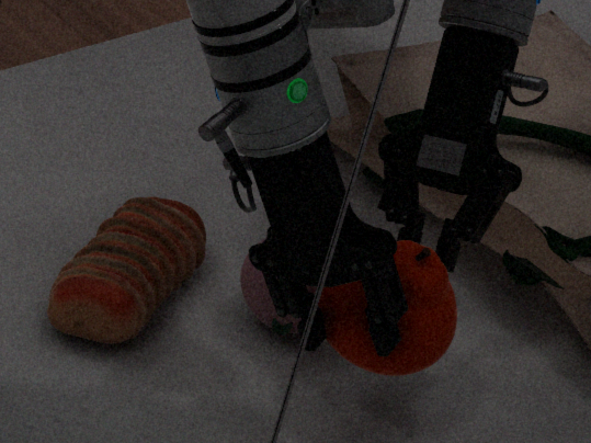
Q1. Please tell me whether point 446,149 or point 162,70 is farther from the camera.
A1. Point 162,70

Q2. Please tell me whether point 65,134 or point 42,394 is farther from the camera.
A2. Point 65,134

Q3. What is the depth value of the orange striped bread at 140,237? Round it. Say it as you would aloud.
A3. One hundred fifty centimetres

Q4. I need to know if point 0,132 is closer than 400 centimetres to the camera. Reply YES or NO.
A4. YES

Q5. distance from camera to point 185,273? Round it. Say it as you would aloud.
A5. One hundred fifty-three centimetres

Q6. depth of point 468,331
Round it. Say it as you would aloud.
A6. One hundred fifty-seven centimetres

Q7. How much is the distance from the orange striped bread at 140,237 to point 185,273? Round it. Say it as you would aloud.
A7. Five centimetres

